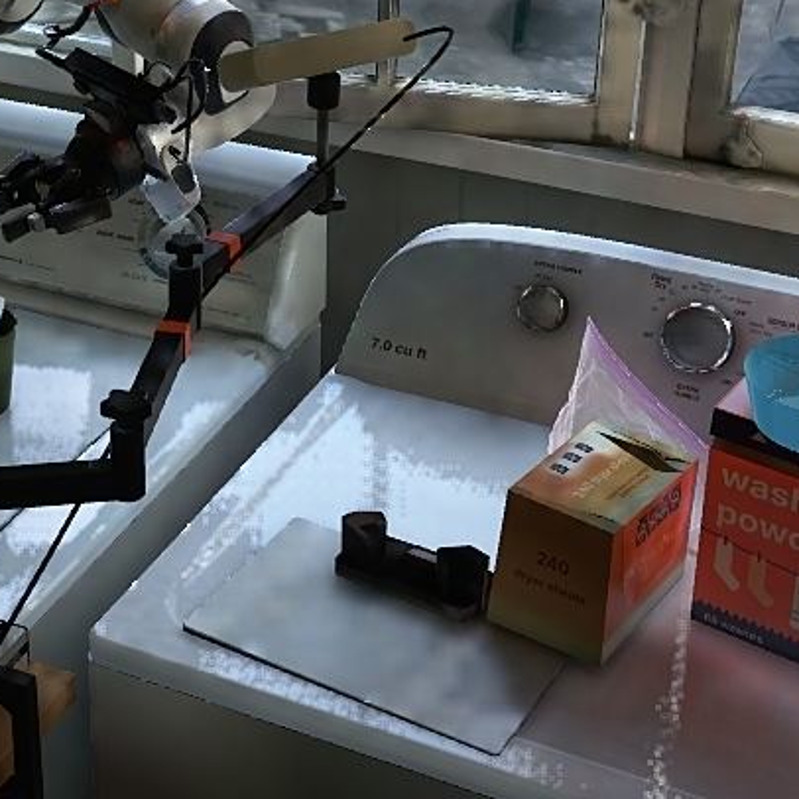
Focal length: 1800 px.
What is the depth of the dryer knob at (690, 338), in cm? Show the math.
Real span ~ 7.1 cm
Endpoints: (661, 338), (736, 338)
Span in pixels = 736 - 661 = 75 px
Depth = focal length * real span / span in pixels = 1800 * 7.1 / 75 = 170.4 cm
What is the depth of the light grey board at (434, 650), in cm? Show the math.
Real span ~ 29.4 cm
Endpoints: (236, 571), (543, 695)
Span in pixels = sqrt((543 - 236)**2 + (695 - 571)**2) = 331 px
Depth = focal length * real span / span in pixels = 1800 * 29.4 / 331 = 159.9 cm
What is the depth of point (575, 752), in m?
1.414
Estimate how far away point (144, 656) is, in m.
1.519
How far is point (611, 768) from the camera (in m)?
1.396
